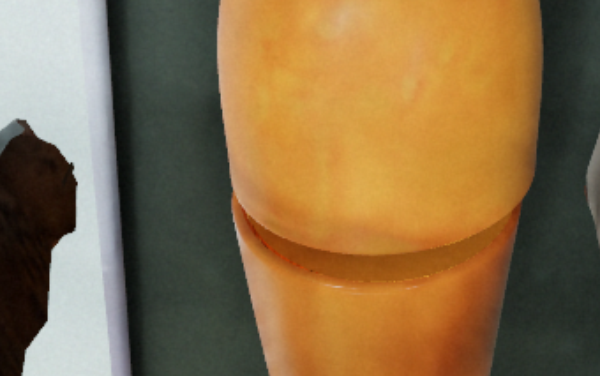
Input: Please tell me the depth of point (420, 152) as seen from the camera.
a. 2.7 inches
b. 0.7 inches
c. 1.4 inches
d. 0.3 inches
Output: a.
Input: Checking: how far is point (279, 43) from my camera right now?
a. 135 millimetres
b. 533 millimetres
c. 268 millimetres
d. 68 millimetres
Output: d.
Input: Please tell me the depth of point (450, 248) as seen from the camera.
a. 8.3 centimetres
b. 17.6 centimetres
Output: a.
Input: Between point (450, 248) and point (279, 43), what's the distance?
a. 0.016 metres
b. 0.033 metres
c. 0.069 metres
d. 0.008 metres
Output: b.
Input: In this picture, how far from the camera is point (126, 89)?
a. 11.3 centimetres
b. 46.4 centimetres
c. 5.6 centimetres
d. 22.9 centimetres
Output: a.
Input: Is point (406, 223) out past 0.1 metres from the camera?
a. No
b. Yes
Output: a.
